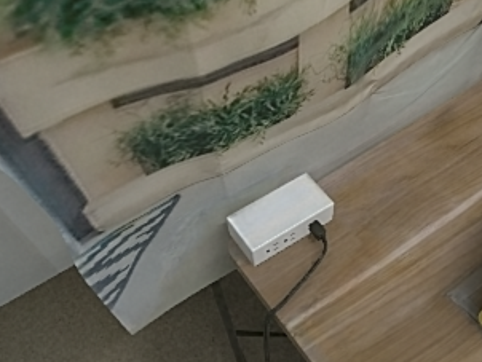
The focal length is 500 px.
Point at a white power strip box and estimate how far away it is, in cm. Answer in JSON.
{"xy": [257, 238], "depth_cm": 67.9}
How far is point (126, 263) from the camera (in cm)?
70.8
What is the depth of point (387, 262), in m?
0.713
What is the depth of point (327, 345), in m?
0.654
